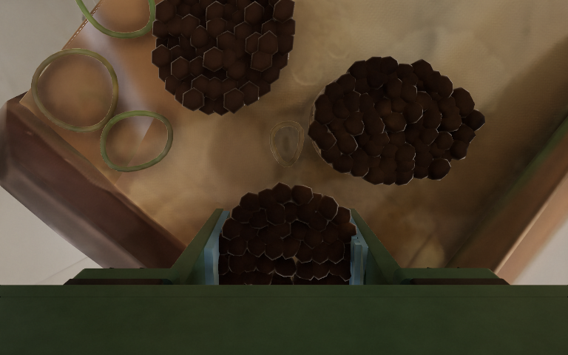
[request] Please compute the straight-line distance between the small brown rubber band at [293, 160] and the green rubber band at [115, 35]. (in m) A rough figure will do. Leave out the unit.
[reply] 0.11
[request] Can you tell if pixel [32, 292] is closer to the camera than the small brown rubber band at [293, 160]?
[reply] Yes.
[request] What is the distance between pixel [197, 191] and the olive rubber band at [81, 52], measured point to point in m? A rough figure will do. Leave out the unit.
[reply] 0.09
[request] Estimate how far from the lens the olive rubber band at [81, 52] is. (in m) A rough figure will do. Leave out the unit.
[reply] 0.20
[request] how far away is the green rubber band at [115, 35] from the camera in this shot
(in m) A rough figure will do. Leave out the unit.
[reply] 0.20
